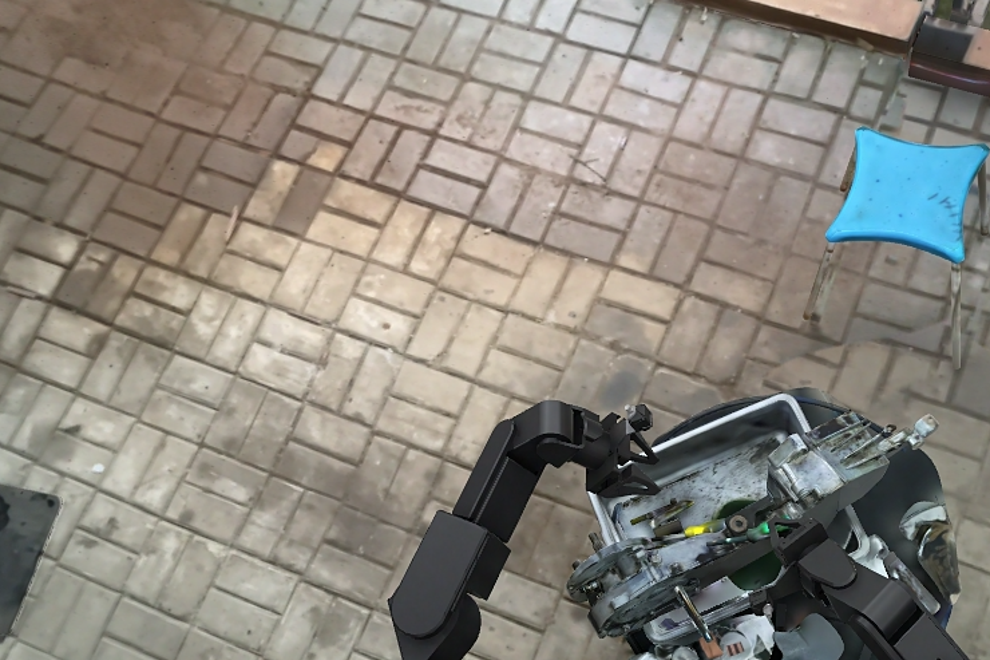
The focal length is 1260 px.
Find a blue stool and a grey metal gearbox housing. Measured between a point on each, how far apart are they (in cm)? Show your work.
Blue stool: pixel (926, 180), depth ≈ 275.7 cm
Grey metal gearbox housing: pixel (827, 449), depth ≈ 183.6 cm
Offset in the image plane ≈ 68.9 cm
Depth offset = 275.7 - 183.6 = 92.1 cm
Straight-line distance = sqrt(offset in the image plane^2 + depth offset^2) = sqrt(68.9^2 + 92.1^2) = 115.0 cm
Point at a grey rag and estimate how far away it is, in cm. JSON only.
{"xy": [816, 655], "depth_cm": 193.4}
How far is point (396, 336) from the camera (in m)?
3.283
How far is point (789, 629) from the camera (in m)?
2.014
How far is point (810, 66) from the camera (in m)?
3.377
